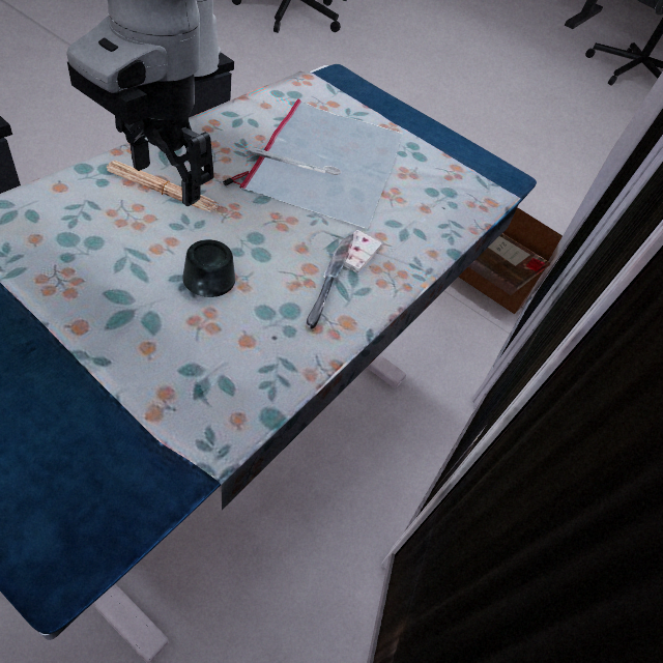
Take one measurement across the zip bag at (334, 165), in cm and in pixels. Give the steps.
Physical size ~ 24.0 cm
Edges: (267, 143), (385, 182)
Size in the image = sqrt((385 - 267)**2 + (182 - 143)**2) = 124 px
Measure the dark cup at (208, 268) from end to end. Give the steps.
Physical size ~ 8.5 cm
Edges: (208, 239), (208, 297)
Size in the image = 297 - 239 = 58 px
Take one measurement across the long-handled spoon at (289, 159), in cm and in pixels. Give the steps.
Physical size ~ 18.0 cm
Edges: (247, 150), (341, 172)
Size in the image = sqrt((341 - 247)**2 + (172 - 150)**2) = 97 px
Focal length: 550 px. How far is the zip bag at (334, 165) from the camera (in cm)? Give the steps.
Distance from the camera = focal length * physical size / size in the image = 550 * 24.0 / 124 = 106.5 cm
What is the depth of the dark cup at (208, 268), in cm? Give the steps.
Distance from the camera = focal length * physical size / size in the image = 550 * 8.5 / 58 = 80.6 cm
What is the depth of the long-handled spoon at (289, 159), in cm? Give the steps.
Distance from the camera = focal length * physical size / size in the image = 550 * 18.0 / 97 = 102.1 cm
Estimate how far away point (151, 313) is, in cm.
76.6
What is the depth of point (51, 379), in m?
0.675
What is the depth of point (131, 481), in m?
0.615
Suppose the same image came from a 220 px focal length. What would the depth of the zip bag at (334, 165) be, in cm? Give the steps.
Distance from the camera = focal length * physical size / size in the image = 220 * 24.0 / 124 = 42.6 cm
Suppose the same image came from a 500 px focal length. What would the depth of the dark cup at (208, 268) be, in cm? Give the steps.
Distance from the camera = focal length * physical size / size in the image = 500 * 8.5 / 58 = 73.3 cm
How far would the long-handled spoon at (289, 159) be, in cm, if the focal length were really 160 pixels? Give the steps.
Distance from the camera = focal length * physical size / size in the image = 160 * 18.0 / 97 = 29.7 cm
